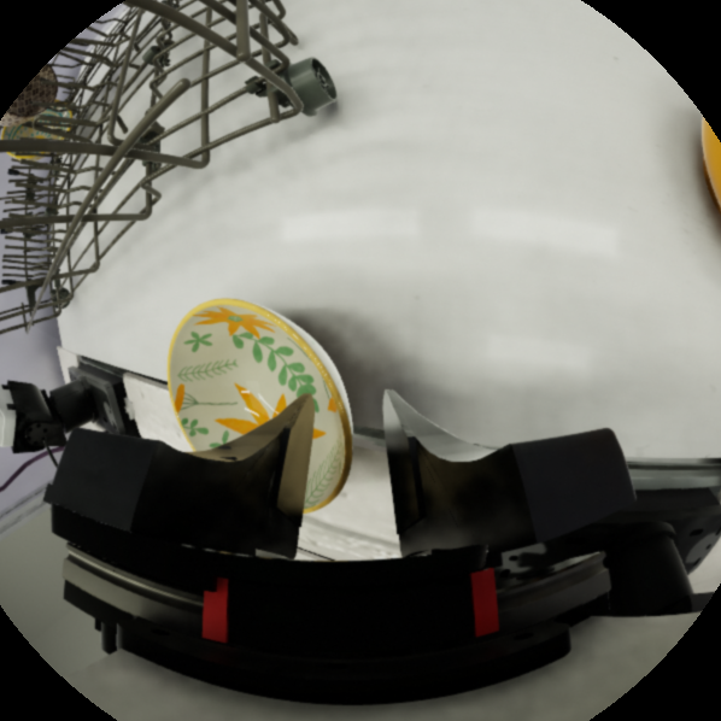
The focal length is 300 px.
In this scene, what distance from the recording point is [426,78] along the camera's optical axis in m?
0.103

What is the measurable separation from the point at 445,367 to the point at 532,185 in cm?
10.4

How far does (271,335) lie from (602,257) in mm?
182

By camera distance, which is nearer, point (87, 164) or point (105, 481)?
point (105, 481)

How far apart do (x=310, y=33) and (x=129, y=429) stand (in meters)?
0.453

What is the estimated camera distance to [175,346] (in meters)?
0.142

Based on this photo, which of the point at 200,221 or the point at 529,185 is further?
the point at 200,221

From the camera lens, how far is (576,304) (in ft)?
0.380

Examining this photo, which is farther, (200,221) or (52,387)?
(52,387)

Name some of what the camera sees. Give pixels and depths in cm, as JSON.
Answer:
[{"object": "grey metal dish rack", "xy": [293, 86], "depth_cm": 9.2}]

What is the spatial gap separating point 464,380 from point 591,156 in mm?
140

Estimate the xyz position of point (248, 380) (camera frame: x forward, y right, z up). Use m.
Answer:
(0.183, -0.073, -0.013)

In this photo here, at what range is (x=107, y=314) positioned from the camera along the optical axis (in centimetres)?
26.1

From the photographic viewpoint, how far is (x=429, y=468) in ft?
0.221

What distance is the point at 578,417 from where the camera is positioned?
12.9cm

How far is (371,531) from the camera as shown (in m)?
0.202

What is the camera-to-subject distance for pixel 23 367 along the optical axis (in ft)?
1.034

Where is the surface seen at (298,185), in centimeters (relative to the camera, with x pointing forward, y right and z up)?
(14.6, -3.5, 10.0)
